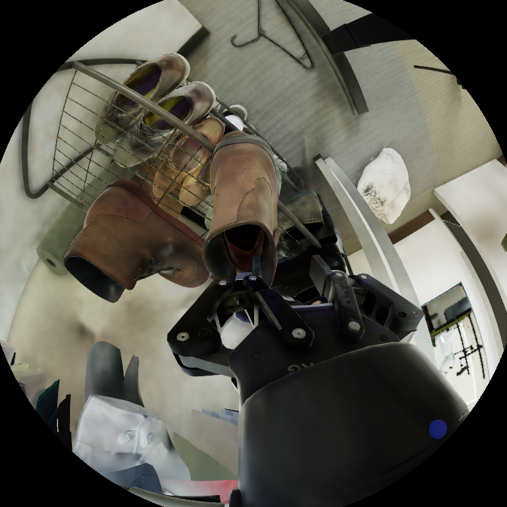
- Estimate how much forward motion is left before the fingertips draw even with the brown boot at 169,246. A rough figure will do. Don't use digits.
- Thirteen centimetres
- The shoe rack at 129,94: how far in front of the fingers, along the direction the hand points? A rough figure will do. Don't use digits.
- Six centimetres
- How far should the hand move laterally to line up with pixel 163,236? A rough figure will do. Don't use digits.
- Eighteen centimetres to the left
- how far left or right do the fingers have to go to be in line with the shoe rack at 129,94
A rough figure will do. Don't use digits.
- Nineteen centimetres to the left
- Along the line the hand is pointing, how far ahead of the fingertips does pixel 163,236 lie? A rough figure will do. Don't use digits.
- Twelve centimetres
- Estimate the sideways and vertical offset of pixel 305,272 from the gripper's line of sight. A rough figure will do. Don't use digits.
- Nine centimetres to the right, twelve centimetres down
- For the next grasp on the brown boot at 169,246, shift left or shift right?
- Left
